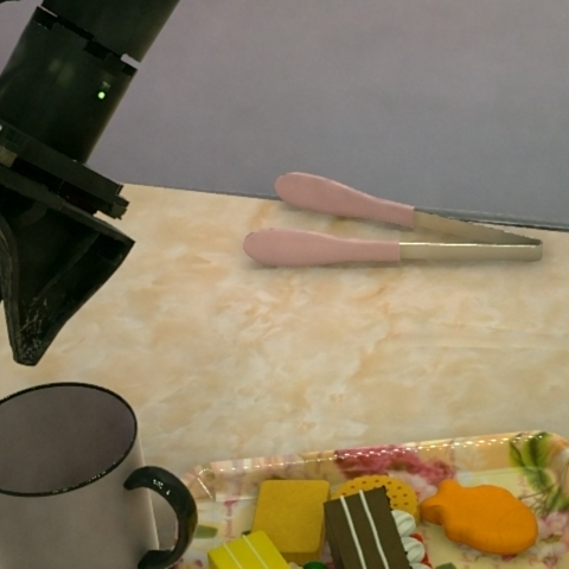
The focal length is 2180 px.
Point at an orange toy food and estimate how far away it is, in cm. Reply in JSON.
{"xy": [506, 518], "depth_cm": 111.1}
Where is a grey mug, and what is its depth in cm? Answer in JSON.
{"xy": [66, 494], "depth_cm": 106.1}
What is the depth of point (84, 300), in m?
1.07
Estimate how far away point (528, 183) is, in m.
1.43
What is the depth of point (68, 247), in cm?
106.0
